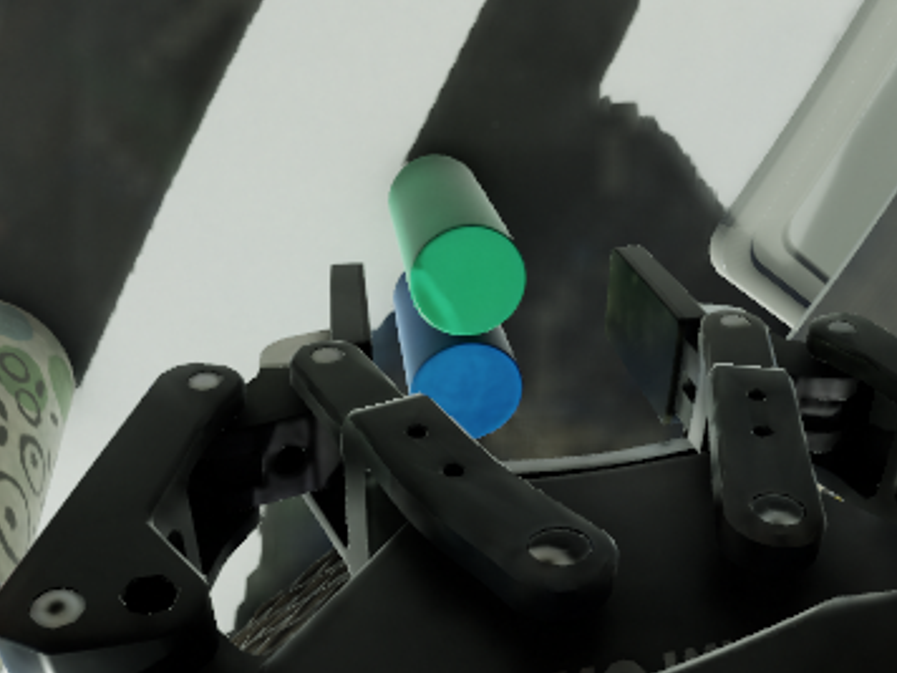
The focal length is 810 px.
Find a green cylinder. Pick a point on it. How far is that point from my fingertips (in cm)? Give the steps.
Where the fingertips would meet: pixel (485, 294), depth ≈ 17.2 cm
Green cylinder: pixel (434, 195), depth ≈ 20.9 cm
Forward = object depth - fingertip depth = 20.9 - 17.2 = 3.7 cm
Right of the fingertips ≈ -0.7 cm
Down from the fingertips ≈ -2.3 cm
Straight-line distance = √(forward² + right² + down²) = √(3.7² + (-0.7)² + (-2.3)²) = 4.4 cm
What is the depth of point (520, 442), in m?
0.279
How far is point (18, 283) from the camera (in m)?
0.255
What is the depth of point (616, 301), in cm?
16.3
